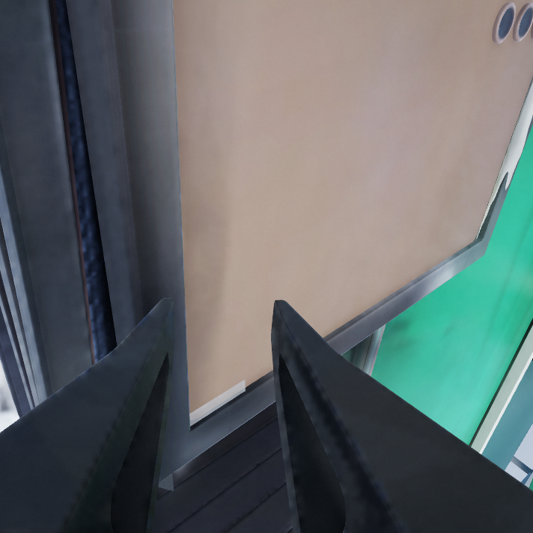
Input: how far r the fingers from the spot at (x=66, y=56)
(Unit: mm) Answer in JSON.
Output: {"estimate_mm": 84}
